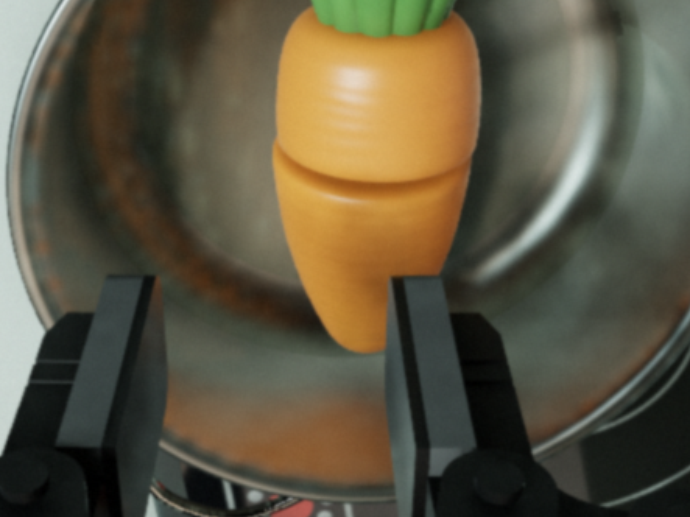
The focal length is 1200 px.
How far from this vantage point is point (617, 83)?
0.238 m

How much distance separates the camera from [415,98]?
198mm

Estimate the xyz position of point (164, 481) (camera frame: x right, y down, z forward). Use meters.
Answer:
(-0.042, 0.052, 0.281)

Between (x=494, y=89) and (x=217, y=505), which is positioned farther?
(x=217, y=505)

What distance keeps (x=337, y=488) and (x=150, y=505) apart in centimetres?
8.3

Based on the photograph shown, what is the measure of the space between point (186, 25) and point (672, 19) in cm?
8.9

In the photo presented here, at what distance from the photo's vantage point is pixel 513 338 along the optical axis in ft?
0.802

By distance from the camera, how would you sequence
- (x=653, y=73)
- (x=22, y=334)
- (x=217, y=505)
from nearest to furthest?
(x=653, y=73) < (x=22, y=334) < (x=217, y=505)

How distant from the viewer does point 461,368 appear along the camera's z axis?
0.488 feet

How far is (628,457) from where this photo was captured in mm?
290

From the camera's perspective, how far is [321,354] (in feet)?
0.832

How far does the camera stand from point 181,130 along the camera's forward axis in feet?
0.778

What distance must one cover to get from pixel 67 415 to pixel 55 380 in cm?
1.3

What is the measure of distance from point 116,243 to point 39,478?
4.62 inches

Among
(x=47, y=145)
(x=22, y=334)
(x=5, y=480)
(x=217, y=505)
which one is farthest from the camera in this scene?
(x=217, y=505)

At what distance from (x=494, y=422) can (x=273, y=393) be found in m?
0.103

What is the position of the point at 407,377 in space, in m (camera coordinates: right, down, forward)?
(0.007, 0.014, 0.140)

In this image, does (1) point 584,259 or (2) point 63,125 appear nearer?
(2) point 63,125

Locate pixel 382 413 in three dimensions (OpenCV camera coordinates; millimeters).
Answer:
(7, 31, 238)

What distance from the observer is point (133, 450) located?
0.141 m

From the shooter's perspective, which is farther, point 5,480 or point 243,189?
point 243,189

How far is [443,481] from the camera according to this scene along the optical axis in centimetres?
12.4

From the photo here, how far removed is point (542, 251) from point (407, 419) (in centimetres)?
12.1
